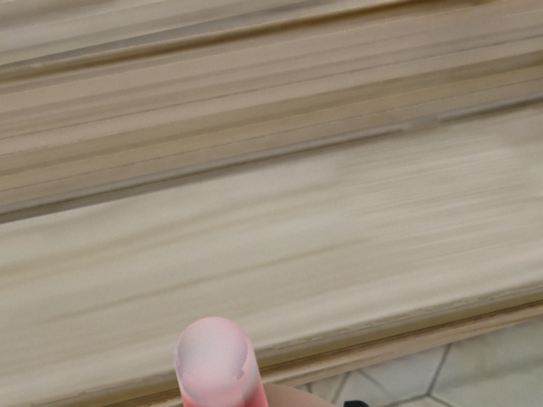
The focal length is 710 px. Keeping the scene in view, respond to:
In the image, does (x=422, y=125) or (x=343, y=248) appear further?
(x=422, y=125)

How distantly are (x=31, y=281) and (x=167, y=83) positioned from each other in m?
0.107

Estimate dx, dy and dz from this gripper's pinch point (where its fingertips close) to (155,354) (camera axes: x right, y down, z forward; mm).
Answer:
(-46, 26, 190)

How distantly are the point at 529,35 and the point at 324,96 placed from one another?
0.108 metres

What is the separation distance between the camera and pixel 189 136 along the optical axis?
34.6 cm

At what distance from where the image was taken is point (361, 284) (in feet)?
1.046

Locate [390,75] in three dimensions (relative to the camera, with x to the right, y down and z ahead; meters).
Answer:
(0.059, -0.063, 0.353)

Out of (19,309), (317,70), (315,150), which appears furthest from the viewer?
(315,150)

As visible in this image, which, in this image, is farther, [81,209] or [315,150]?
[315,150]

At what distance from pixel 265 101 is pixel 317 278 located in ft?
0.292

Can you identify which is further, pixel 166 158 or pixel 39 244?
pixel 166 158

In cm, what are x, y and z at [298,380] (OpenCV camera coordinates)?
(1.3, 8.4, 33.8)

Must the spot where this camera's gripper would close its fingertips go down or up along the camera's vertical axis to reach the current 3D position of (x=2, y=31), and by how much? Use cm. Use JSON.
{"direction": "up", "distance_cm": 10.1}

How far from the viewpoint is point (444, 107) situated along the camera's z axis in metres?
0.380

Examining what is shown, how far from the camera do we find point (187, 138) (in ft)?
1.133

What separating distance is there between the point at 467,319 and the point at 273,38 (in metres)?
0.161

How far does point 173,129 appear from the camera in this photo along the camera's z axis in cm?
34.2

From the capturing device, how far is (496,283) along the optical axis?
1.048 feet

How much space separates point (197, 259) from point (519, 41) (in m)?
0.194

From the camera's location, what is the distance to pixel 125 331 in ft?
1.000

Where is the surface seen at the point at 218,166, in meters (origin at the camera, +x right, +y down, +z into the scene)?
(-0.028, -0.019, 0.372)

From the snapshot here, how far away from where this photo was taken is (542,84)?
389 mm

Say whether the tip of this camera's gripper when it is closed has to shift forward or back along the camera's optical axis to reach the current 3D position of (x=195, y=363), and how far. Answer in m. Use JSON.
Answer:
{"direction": "back", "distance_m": 0.066}

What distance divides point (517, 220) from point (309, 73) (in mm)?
121

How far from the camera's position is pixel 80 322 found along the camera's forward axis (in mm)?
307

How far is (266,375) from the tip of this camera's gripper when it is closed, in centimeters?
22.2

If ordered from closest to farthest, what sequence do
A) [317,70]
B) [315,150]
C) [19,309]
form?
[19,309] → [317,70] → [315,150]
